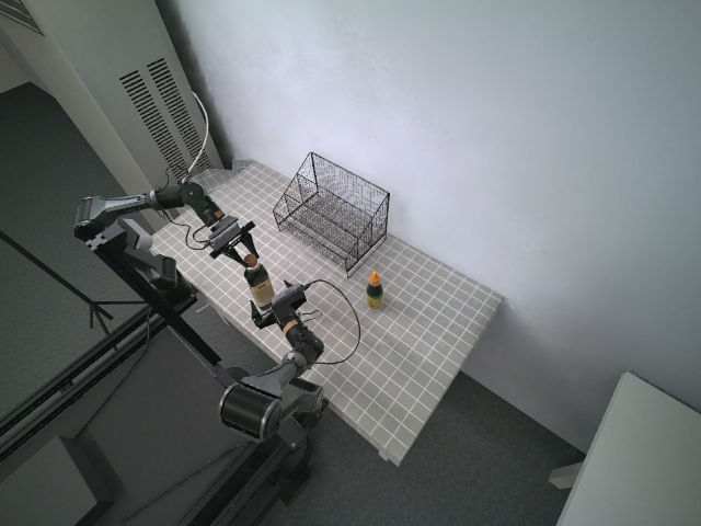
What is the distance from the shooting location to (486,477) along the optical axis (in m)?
1.498

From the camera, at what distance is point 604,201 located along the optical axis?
2.488ft

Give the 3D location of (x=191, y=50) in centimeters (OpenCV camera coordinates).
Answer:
(-62.5, -83.2, 139.3)

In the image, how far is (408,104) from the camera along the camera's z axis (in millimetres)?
913

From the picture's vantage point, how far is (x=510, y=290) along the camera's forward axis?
3.731 ft

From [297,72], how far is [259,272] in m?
0.626

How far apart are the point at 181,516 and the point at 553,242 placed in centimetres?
114.4

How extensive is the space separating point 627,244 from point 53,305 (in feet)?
8.985

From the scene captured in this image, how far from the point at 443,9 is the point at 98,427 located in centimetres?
136.1

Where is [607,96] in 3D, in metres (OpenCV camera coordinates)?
(0.457, -0.295, 0.632)

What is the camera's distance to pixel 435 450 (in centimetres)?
156.5

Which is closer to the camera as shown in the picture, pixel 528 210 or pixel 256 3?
pixel 528 210

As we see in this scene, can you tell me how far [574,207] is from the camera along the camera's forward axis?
0.811 m

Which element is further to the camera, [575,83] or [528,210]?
[528,210]

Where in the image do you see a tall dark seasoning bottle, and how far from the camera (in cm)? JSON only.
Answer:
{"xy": [263, 294], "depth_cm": 108.3}

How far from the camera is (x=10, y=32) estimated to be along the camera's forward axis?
4.108 ft

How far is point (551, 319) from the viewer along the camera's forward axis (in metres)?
1.106

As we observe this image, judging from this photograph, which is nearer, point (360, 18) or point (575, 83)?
point (575, 83)
